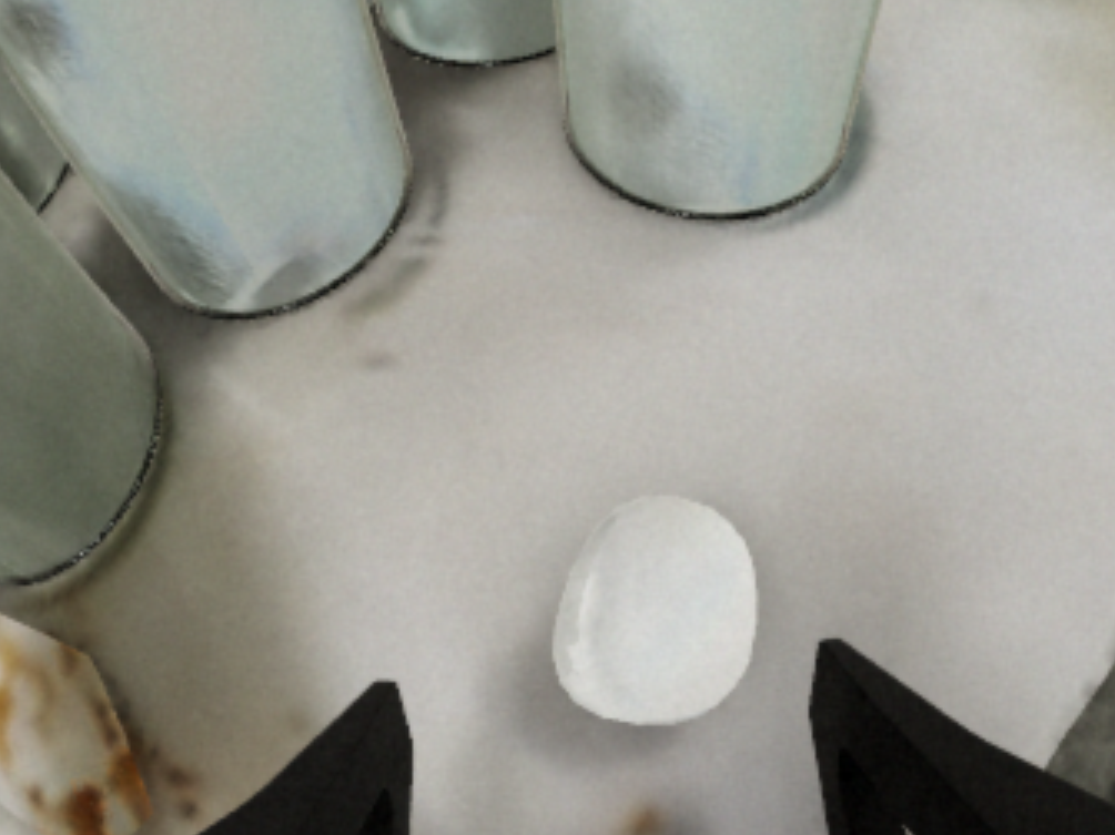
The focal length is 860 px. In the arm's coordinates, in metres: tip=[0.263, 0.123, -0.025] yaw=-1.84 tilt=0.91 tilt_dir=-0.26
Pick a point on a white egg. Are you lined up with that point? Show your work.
White egg: pixel (660, 653)
Going straight down, the gripper lands at: (610, 712)
Offset right in the picture: about 0.008 m
Offset up in the picture: about 0.007 m
Picture right, in the arm's axes = (cos(yaw), sin(yaw)) = (cos(-1.84), sin(-1.84)) = (-0.266, -0.964)
Picture up, in the arm's axes = (-sin(yaw), cos(yaw)) = (0.964, -0.266)
Move = offset right * picture right + offset up * picture up = 0.008 * (-0.266, -0.964) + 0.007 * (0.964, -0.266) = (0.005, -0.010) m
New position = tip + move = (0.263, 0.123) + (0.005, -0.010) = (0.268, 0.113) m
Length of the move = sqrt(0.005^2 + (-0.010)^2) = 0.011 m
Lined up (within 0.02 m)? 0.011 < 0.02, so yes
